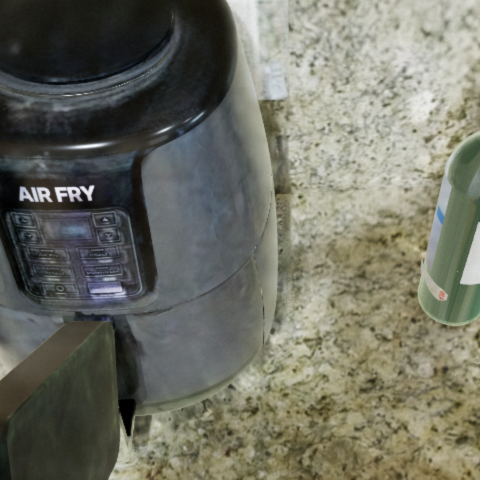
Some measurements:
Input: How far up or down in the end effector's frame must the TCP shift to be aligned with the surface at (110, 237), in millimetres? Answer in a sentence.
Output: The gripper's vertical error to the surface at (110, 237), expressed in its own frame, is 49 millimetres down.
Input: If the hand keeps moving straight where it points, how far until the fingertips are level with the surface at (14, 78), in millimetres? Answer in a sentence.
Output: The gripper's remaining advance to be level with the surface at (14, 78) is 393 millimetres.
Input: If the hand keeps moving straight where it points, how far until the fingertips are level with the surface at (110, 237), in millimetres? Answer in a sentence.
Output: The gripper's remaining advance to be level with the surface at (110, 237) is 395 millimetres.
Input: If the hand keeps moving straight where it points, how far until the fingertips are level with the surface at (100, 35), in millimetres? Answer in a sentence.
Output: The gripper's remaining advance to be level with the surface at (100, 35) is 412 millimetres.
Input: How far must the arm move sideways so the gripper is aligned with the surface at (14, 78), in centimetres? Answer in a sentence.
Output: Measured left/right from the fingertips, the surface at (14, 78) sits 20.9 centimetres left.
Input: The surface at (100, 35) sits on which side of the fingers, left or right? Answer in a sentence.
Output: To bring the tool in line with the surface at (100, 35), nudge it left.
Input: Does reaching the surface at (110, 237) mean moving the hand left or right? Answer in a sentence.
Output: To grasp the surface at (110, 237), the jaws have to slide left.
